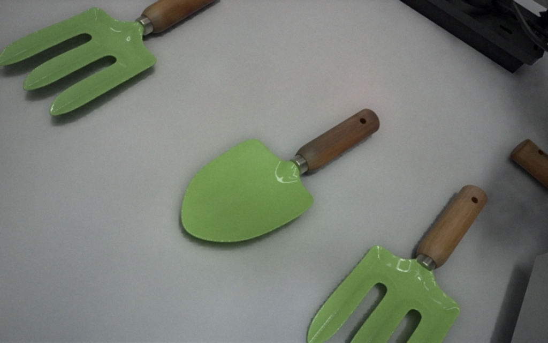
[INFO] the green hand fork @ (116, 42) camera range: 13 inches
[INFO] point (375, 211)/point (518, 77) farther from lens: point (518, 77)
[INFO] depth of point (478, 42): 18 inches
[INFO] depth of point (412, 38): 17 inches
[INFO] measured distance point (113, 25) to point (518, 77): 16 inches
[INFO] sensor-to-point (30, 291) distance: 10 inches
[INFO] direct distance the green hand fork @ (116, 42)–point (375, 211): 10 inches
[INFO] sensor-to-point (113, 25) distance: 13 inches
